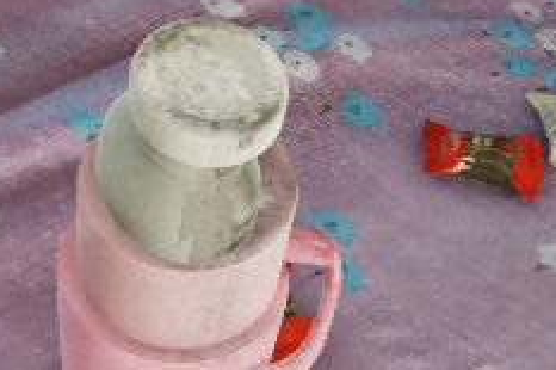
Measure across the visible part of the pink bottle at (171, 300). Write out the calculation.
Physical size ≈ 9.7 cm
Opposite edges: (55, 263), (322, 349)
Apparent size = √((322 - 55)² + (349 - 263)²) = 281 px
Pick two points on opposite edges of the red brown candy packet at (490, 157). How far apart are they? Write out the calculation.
Physical size ≈ 6.2 cm
Opposite edges: (422, 140), (541, 171)
Apparent size = √((541 - 422)² + (171 - 140)²) = 123 px
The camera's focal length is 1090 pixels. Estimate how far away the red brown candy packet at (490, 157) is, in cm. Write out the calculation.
Distance from the camera = focal length × physical size / apparent size = 1090 × 6.2 / 123 = 54.9 cm
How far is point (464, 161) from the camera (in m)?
0.546
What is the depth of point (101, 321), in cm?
35.7
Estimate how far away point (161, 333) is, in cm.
34.7
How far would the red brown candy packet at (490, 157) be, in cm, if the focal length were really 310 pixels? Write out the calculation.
Distance from the camera = focal length × physical size / apparent size = 310 × 6.2 / 123 = 15.6 cm
